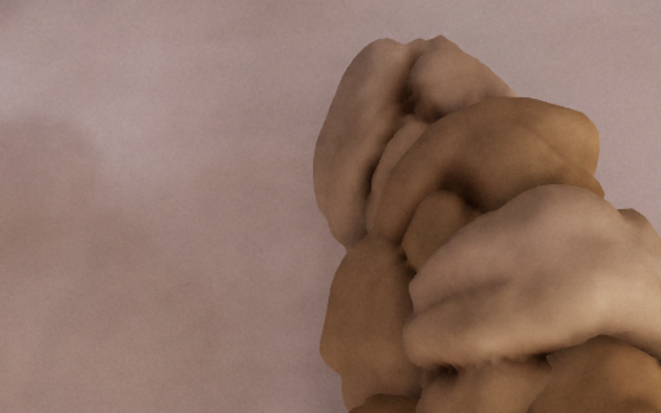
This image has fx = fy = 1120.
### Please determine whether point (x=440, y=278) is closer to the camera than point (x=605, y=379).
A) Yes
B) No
B) No

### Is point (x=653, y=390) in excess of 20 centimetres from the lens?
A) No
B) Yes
A) No

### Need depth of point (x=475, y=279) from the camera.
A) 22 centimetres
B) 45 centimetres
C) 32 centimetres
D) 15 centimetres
D) 15 centimetres

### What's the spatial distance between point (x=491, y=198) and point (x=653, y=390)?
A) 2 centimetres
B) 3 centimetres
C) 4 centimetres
C) 4 centimetres

